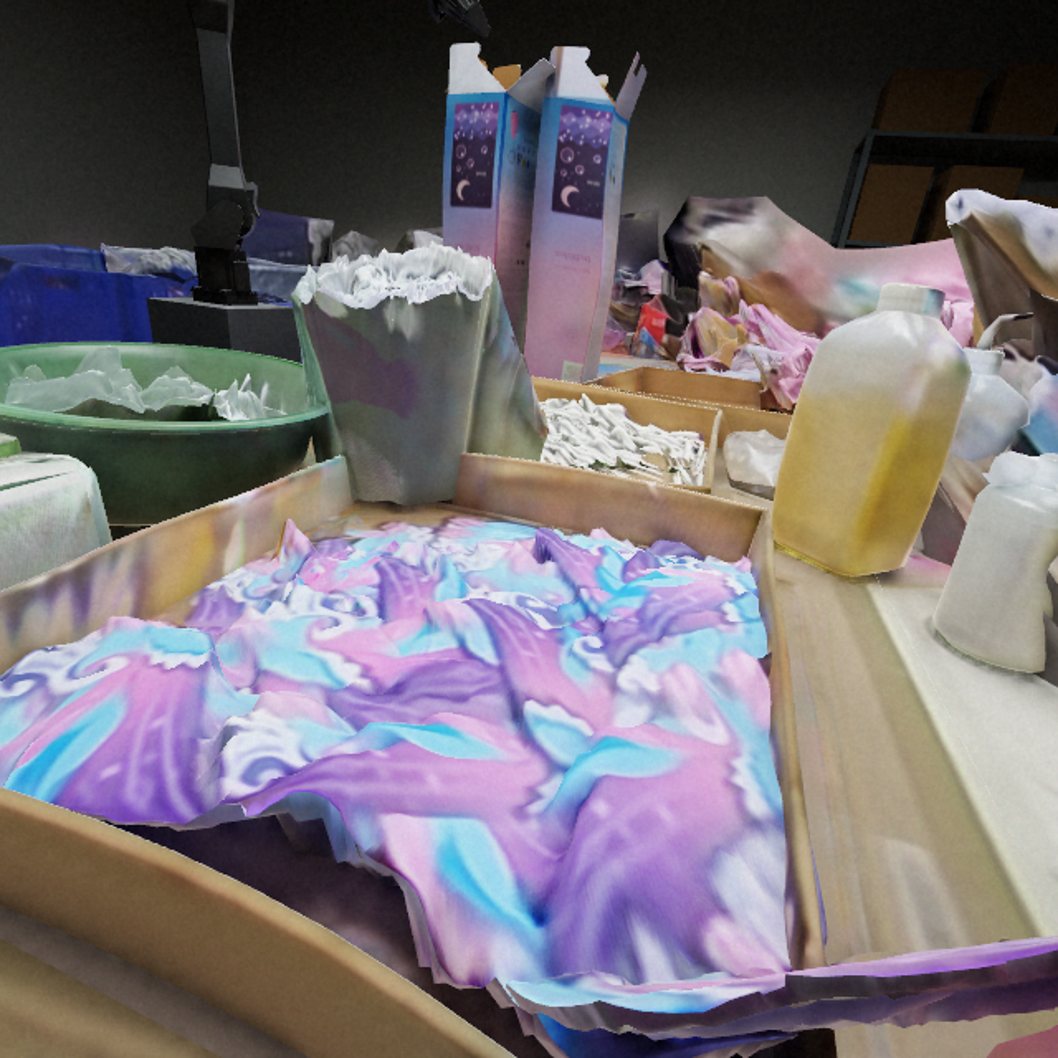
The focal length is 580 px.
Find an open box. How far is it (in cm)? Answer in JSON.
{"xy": [587, 194], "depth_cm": 80.7}
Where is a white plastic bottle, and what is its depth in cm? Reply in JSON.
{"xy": [996, 609], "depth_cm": 35.6}
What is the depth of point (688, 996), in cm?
11.8
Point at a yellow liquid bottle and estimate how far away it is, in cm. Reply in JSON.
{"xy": [903, 438], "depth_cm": 41.0}
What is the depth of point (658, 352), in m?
1.79
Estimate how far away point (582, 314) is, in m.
0.86
